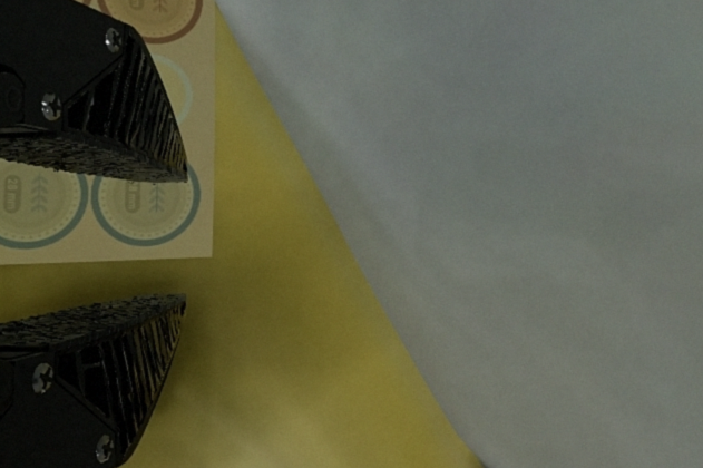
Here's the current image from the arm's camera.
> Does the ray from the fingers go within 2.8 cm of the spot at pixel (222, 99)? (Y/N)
N
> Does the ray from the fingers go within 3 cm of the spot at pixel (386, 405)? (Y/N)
N
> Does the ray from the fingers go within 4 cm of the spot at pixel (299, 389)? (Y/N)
N
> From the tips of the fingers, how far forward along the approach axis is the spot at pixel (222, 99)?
2.2 cm
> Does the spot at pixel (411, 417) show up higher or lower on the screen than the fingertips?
lower
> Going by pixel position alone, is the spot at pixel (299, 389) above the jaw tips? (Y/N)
N
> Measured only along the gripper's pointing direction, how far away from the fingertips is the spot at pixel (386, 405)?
5.1 cm
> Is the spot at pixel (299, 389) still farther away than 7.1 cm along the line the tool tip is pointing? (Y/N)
N
